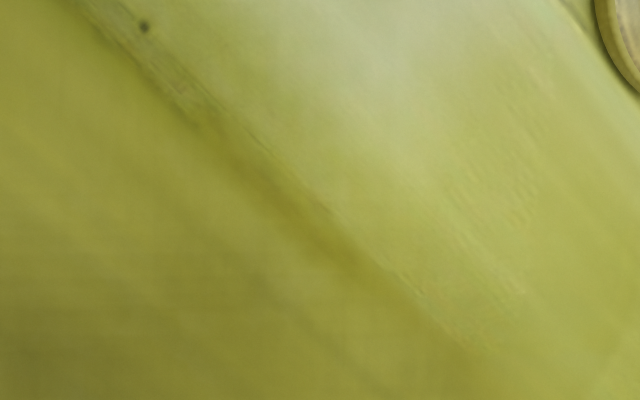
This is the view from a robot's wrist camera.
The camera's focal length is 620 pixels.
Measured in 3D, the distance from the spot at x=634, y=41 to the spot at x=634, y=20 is 5 mm.
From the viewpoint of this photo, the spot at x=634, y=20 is 147 mm away.
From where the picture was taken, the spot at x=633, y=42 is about 148 mm away.
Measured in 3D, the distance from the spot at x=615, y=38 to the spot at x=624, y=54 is 5 mm.
